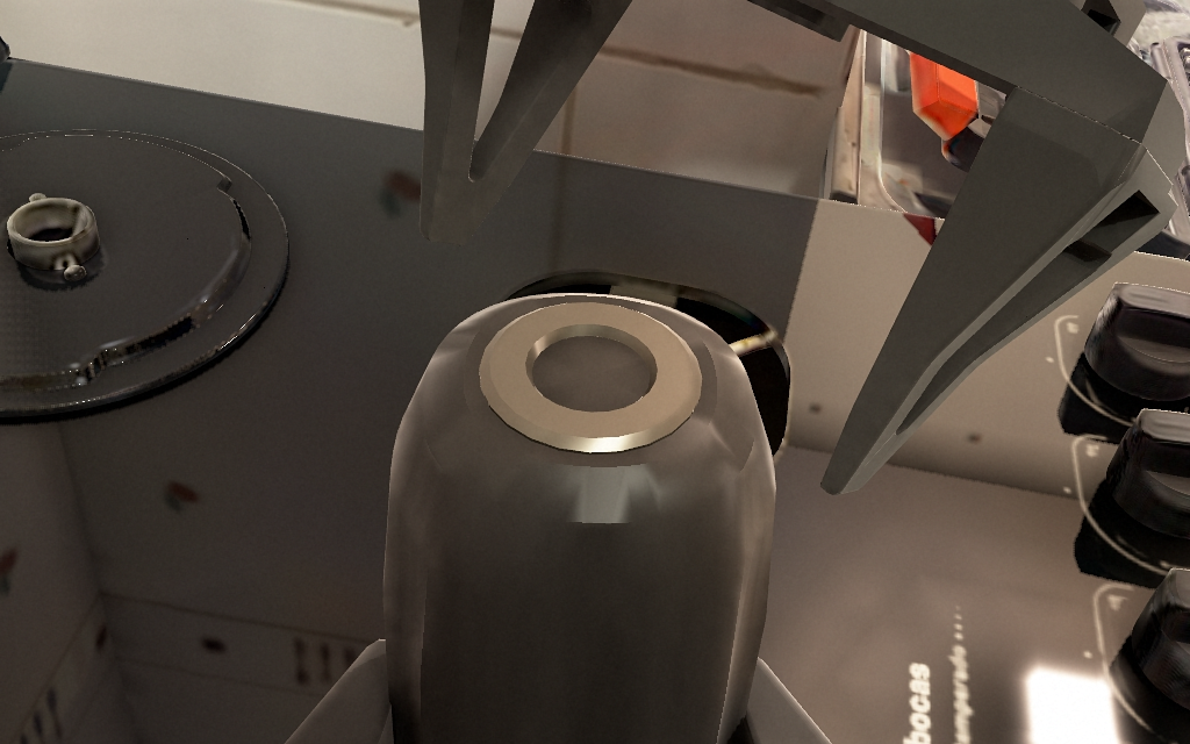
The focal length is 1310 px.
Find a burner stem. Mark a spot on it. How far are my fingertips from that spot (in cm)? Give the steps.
Where the fingertips would meet: pixel (562, 702), depth ≈ 11.1 cm
Burner stem: pixel (63, 221), depth ≈ 47.4 cm
Forward = object depth − fingertip depth = 47.4 − 11.1 = 36.3 cm
Right of the fingertips ≈ -19.0 cm
Down from the fingertips ≈ -8.2 cm
Distance = √(forward² + right² + down²) = √(36.3² + (-19.0)² + (-8.2)²) = 41.8 cm
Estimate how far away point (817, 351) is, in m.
0.475
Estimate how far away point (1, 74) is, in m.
0.562
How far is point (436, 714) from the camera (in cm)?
8.3
